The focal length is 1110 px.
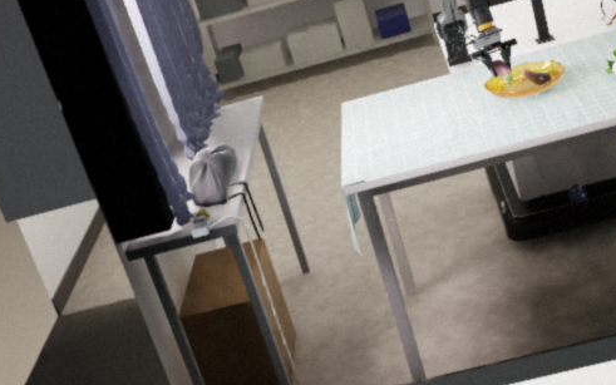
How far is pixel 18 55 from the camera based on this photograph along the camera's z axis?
3035 mm

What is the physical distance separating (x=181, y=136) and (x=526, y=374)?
1.325 meters

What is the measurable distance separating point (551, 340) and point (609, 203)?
755 mm

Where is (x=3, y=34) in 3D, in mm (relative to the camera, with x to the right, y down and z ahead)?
(-825, -428, 3013)

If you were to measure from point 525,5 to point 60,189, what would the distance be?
202.0 centimetres

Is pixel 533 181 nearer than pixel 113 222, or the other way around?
pixel 113 222

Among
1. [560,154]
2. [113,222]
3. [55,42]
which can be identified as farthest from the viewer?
[560,154]

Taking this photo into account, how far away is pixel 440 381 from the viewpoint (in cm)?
333.1

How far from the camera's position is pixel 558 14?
403.4 cm

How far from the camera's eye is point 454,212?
4.546 metres

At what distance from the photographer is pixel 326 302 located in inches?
163.39

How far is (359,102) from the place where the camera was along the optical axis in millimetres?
3765

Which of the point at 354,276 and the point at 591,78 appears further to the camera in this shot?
the point at 354,276

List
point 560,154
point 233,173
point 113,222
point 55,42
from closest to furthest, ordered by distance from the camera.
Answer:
point 55,42, point 113,222, point 233,173, point 560,154

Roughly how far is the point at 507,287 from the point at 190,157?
3.919 feet

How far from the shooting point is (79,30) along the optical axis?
9.659ft

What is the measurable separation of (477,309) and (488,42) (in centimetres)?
98.8

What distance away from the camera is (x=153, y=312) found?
11.091 feet

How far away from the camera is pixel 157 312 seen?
3.418 meters

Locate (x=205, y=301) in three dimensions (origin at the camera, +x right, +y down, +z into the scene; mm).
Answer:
(-327, 347, 3523)

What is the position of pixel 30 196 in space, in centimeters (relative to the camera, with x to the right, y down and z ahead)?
(-79.7, 1.1, 319.6)

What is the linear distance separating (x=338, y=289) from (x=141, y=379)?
0.809 meters

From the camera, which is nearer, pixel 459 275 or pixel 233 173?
pixel 233 173
